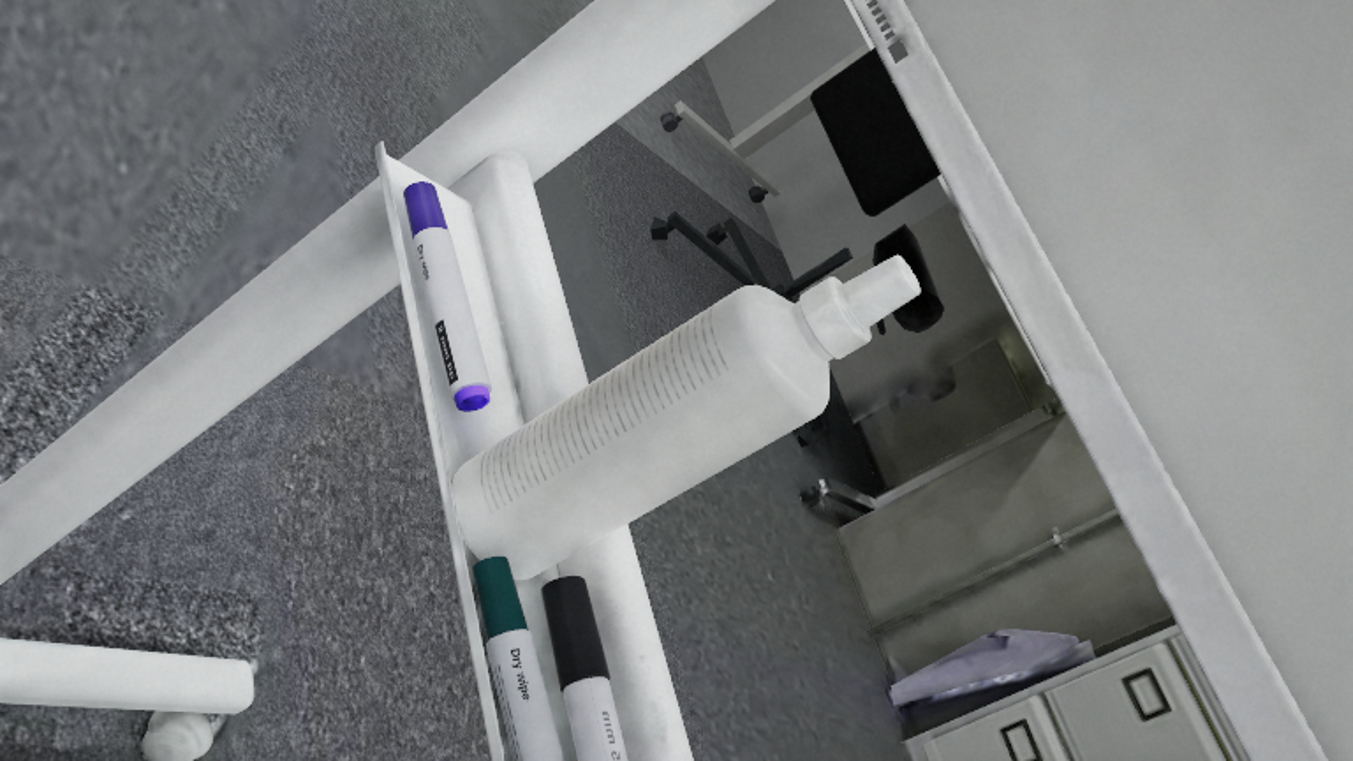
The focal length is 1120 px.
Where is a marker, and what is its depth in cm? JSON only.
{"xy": [594, 728], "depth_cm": 40.7}
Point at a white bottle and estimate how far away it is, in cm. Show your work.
Position in the image: (663, 439)
Opposite edges: (604, 374), (676, 496)
Apparent size = √((676 - 604)² + (496 - 374)²) = 142 px
Physical size ≈ 5.1 cm
Depth = focal length × physical size / apparent size = 1120 × 5.1 / 142 = 40.2 cm
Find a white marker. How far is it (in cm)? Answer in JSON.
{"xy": [464, 333], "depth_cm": 46.7}
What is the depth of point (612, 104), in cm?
56.7
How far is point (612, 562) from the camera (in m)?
0.46
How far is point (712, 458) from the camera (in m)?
0.39
